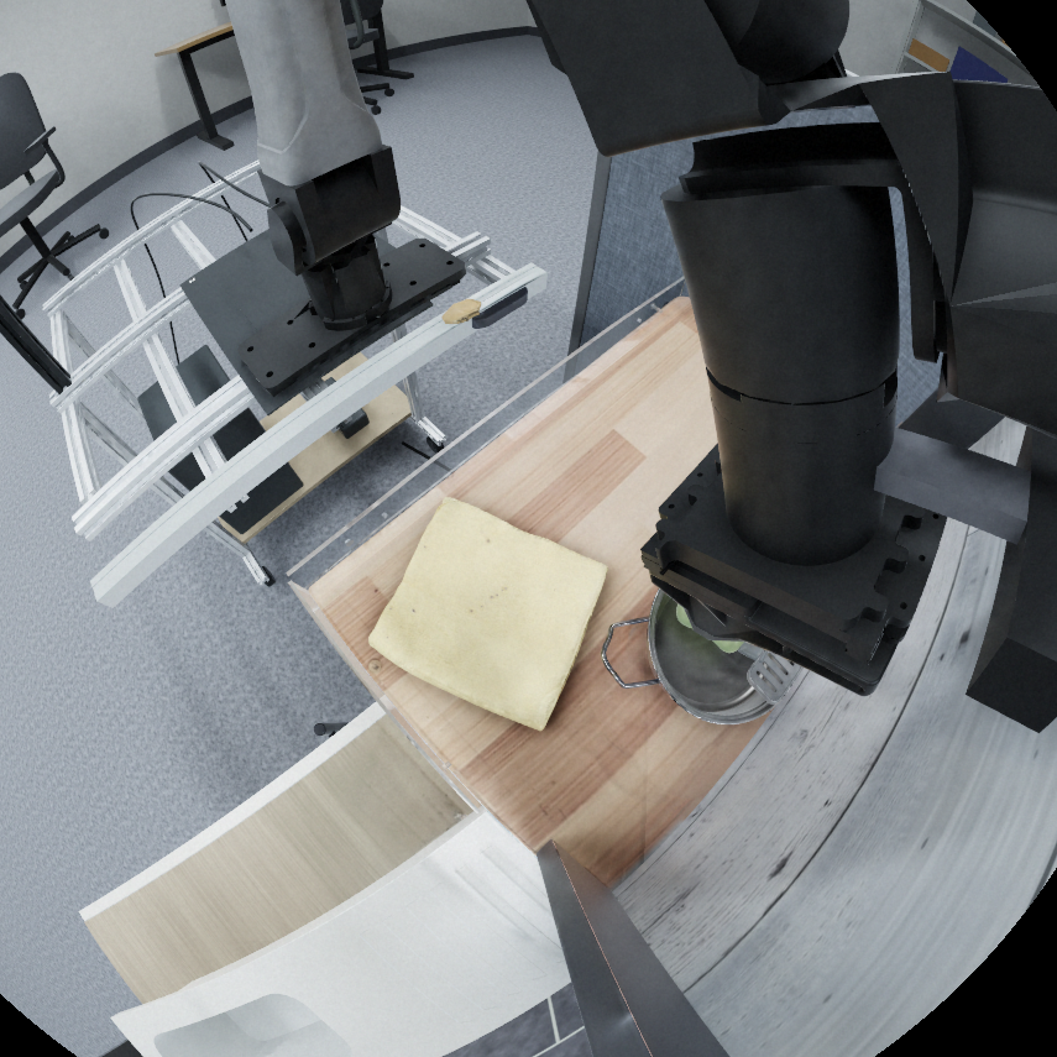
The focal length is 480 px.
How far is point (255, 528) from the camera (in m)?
0.846
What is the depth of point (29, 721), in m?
0.721
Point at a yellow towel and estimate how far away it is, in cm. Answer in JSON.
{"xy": [466, 610], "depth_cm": 25.3}
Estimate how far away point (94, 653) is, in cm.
81.3
